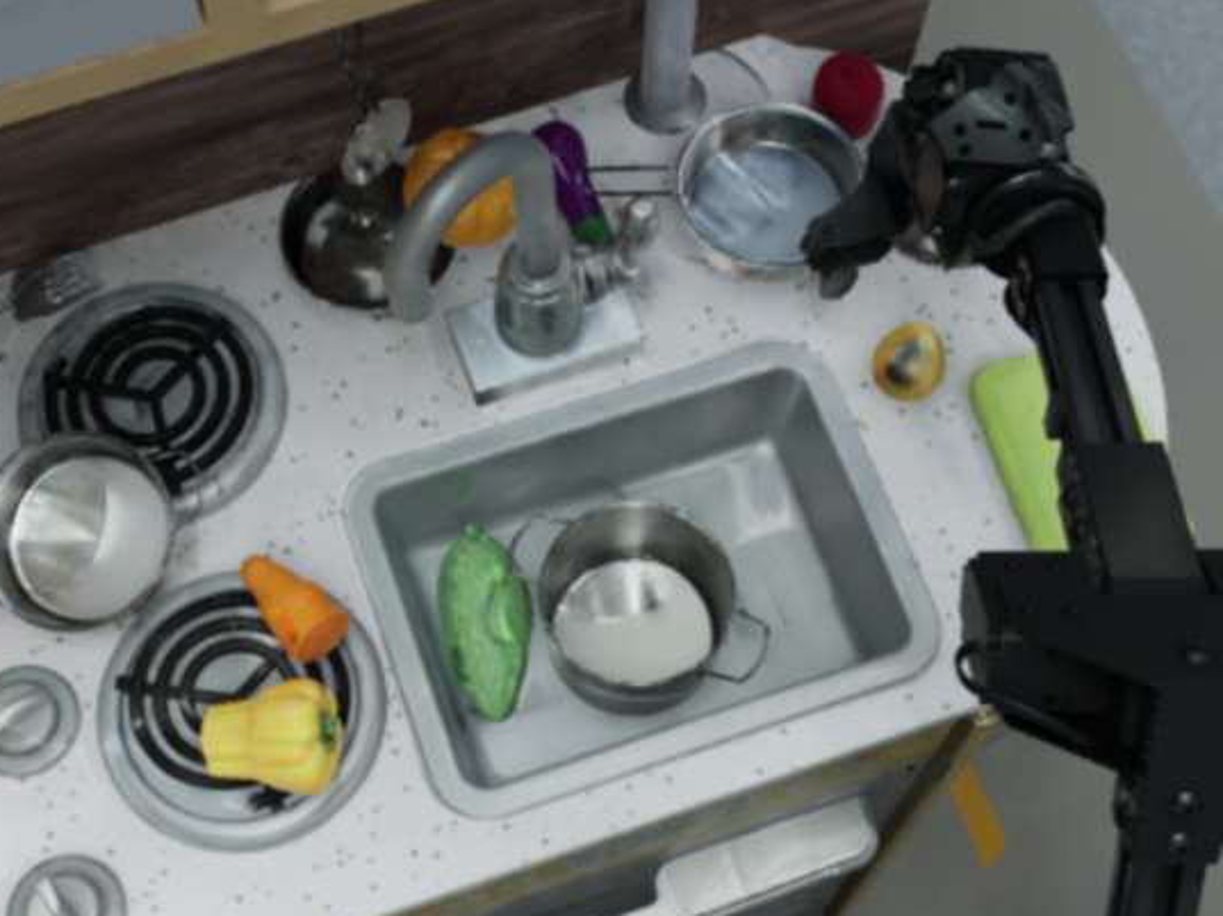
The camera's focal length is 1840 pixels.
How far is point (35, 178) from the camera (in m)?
0.920
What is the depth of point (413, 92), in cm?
96.3
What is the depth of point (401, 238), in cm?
76.3
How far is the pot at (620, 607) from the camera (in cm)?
92.0
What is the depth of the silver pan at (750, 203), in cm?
99.9
